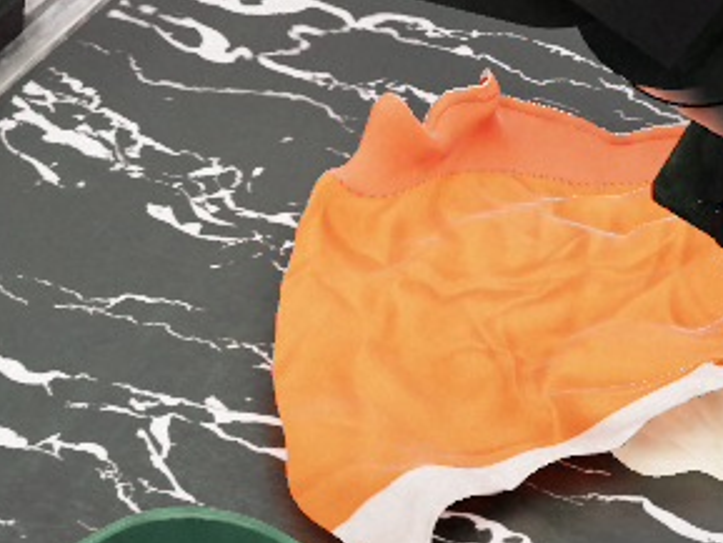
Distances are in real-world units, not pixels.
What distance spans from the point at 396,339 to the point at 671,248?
108 mm

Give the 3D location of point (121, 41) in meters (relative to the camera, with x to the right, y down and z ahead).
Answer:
(-0.086, -0.082, 1.139)

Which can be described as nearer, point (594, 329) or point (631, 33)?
point (631, 33)

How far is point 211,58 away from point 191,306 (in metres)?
0.163

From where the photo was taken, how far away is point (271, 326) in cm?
99.3

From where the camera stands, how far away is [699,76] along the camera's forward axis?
63.7 cm

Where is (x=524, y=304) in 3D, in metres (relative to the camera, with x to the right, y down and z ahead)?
(0.051, 0.010, 0.995)

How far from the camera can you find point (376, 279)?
99.5 centimetres

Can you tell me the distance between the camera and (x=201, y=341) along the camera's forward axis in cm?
98.1

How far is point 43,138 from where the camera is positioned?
1.074m

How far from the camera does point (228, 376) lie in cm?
96.7

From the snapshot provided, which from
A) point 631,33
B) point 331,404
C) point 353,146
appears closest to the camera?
point 631,33

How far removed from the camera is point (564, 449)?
93.9 centimetres

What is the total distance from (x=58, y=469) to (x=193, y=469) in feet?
0.129

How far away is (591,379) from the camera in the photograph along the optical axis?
3.164 ft

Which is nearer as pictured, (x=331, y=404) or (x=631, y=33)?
(x=631, y=33)

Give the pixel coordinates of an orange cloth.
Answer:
(489,344)

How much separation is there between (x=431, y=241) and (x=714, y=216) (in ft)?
0.820
